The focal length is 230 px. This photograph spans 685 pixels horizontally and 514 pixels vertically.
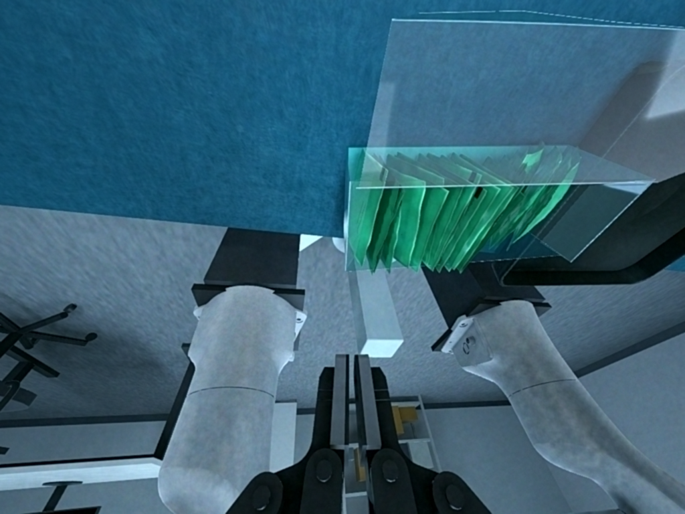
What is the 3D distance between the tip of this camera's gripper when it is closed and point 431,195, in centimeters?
15.7

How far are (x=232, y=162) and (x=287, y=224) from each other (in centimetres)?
9.0

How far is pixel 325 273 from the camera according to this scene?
1.42 m

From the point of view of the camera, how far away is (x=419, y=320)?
1900 mm

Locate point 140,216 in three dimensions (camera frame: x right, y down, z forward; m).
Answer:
(-0.236, -0.047, 0.269)

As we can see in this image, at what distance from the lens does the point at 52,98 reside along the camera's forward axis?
0.621ft

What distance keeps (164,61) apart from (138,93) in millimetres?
37

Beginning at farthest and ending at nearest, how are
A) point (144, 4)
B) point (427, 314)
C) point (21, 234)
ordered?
point (427, 314), point (21, 234), point (144, 4)

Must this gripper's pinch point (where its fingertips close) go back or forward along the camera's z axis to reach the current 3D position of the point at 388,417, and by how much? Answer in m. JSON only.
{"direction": "back", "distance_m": 0.020}

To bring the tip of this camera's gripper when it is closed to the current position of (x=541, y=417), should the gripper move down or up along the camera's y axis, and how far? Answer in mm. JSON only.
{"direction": "down", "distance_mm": 184}

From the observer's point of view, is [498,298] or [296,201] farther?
[498,298]

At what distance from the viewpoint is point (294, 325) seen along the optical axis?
38.3 centimetres

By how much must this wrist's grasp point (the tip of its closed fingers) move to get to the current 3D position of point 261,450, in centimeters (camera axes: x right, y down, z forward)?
(-9.4, 15.6, 14.4)

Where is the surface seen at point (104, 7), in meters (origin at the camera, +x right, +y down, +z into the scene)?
(-0.163, -0.172, 0.158)

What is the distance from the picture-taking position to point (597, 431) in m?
0.31

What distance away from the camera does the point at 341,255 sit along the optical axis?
133.0cm

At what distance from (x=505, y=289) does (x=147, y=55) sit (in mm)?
604

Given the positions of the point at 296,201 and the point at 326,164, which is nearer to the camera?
the point at 326,164

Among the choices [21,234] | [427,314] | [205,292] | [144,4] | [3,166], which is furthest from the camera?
[427,314]

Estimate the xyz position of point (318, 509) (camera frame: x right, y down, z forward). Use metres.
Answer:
(-0.007, 0.073, 0.067)

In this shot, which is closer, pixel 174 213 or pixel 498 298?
pixel 174 213

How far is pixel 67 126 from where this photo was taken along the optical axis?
0.668 feet

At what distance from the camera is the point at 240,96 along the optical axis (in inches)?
7.81

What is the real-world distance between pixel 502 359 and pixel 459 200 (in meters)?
0.37

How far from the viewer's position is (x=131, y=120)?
20.4cm

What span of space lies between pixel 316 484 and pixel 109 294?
76.47 inches

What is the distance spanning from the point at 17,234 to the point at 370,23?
1.78m
